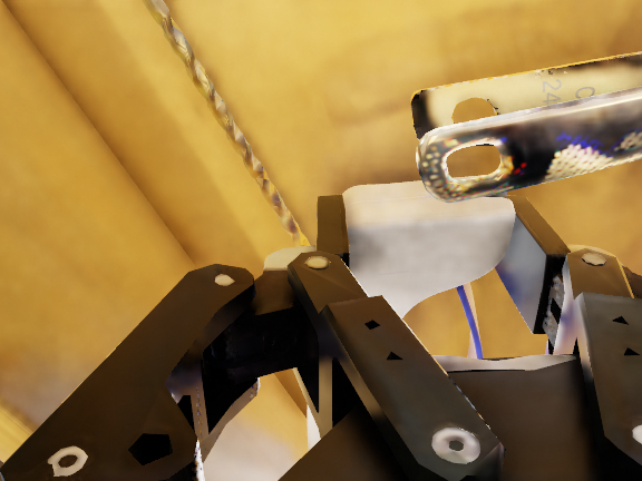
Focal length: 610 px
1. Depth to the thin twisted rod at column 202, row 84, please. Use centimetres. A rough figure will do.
16
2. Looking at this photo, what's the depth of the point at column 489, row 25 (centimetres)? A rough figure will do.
16
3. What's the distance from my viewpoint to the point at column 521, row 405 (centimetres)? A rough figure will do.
9
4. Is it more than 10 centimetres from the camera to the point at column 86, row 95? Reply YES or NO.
YES
